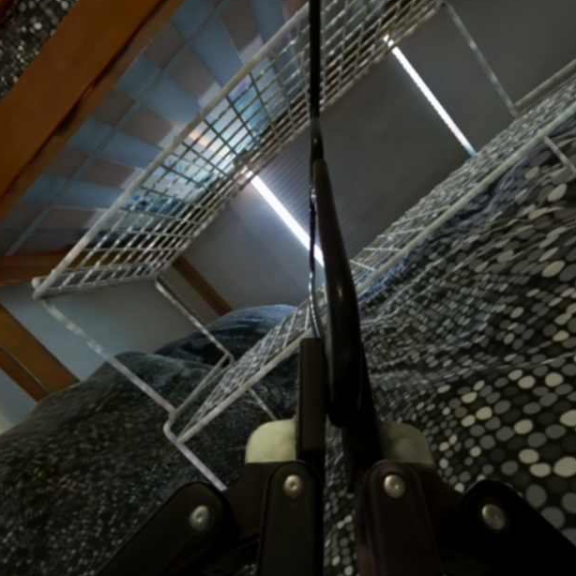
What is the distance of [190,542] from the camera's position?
6.5 cm

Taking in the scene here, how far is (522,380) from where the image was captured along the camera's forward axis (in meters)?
0.294

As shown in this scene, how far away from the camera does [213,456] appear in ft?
1.656

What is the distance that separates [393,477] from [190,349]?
3.264 feet

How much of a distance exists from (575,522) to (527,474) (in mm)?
37

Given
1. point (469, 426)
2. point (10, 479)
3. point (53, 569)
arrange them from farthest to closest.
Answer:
point (10, 479), point (53, 569), point (469, 426)

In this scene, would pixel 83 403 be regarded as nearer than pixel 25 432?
No

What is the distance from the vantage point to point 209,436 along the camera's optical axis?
21.88 inches

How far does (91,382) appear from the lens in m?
0.694

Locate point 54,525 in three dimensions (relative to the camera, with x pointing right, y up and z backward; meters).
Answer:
(-0.254, -0.261, -0.398)

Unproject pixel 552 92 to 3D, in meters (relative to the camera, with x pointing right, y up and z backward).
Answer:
(0.315, 0.230, -0.446)

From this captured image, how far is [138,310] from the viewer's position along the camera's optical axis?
4.693 ft

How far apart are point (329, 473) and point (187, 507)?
0.361 metres

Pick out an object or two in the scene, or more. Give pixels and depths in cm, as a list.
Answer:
- white wire rack (501,141): 42.9 cm

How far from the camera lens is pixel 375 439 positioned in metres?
0.082

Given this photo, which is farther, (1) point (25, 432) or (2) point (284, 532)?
(1) point (25, 432)

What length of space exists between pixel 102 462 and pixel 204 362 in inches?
18.25

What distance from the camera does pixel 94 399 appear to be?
0.624 metres
